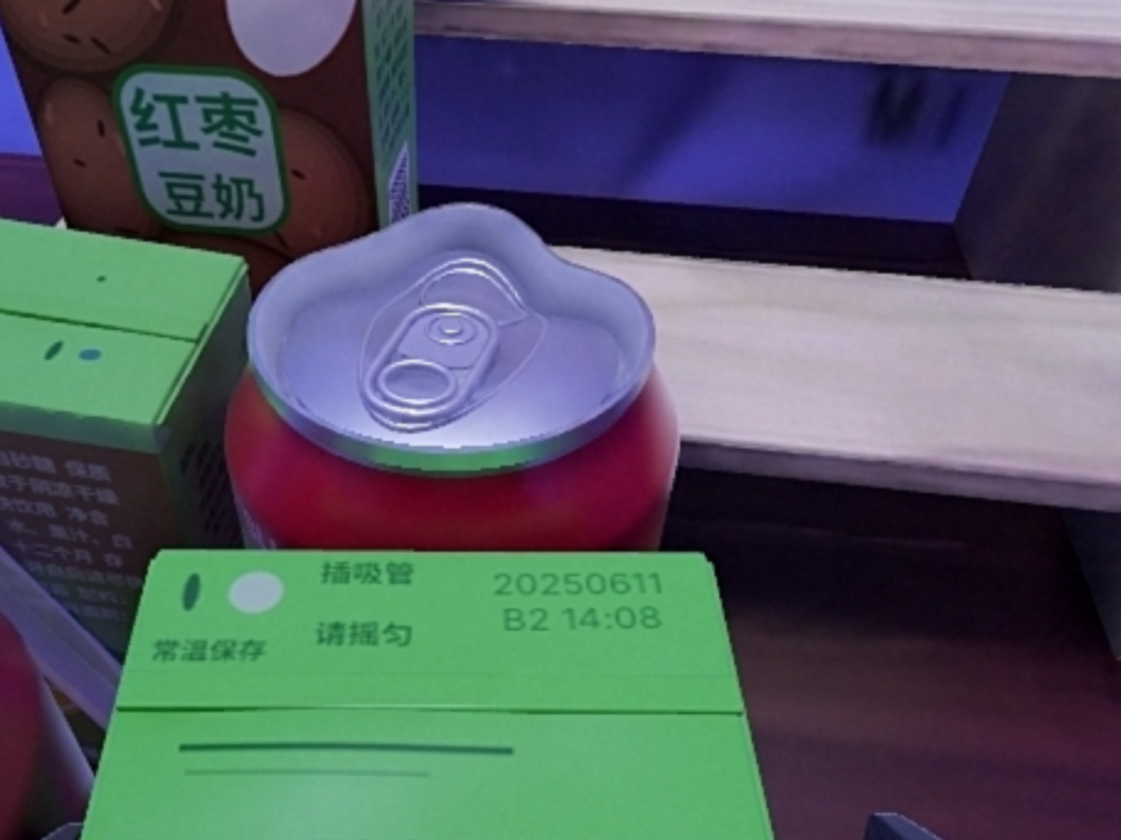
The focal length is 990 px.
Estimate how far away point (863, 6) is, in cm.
21.4
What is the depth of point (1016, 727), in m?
0.220
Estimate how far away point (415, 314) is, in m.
0.136
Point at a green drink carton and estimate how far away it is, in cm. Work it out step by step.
Location: (279, 722)
Edges: (86, 815), (768, 815)
Size in pixels = 768 - 86 = 682 px
True size ~ 6.3 cm
Distance from the camera = focal length * true size / size in pixels = 990 * 6.3 / 682 = 9.1 cm
